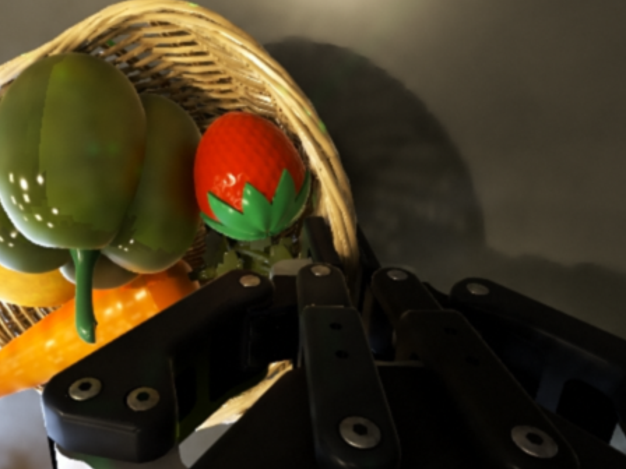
**In terms of depth, which comes first from the camera: point (387,302) or the red fruit at pixel (252,184)?**
Point (387,302).

**Which has more distance from the camera: point (268,328) or point (106,257)?**
Point (106,257).

**Assess if point (521,35) is at a larger distance from the camera than point (9,98).**
Yes.

**What depth would a depth sensor at the camera report for point (429,454)?**
~8 cm.

**Which is the far one, the green produce at pixel (70,191) or point (6,404)?**
Point (6,404).

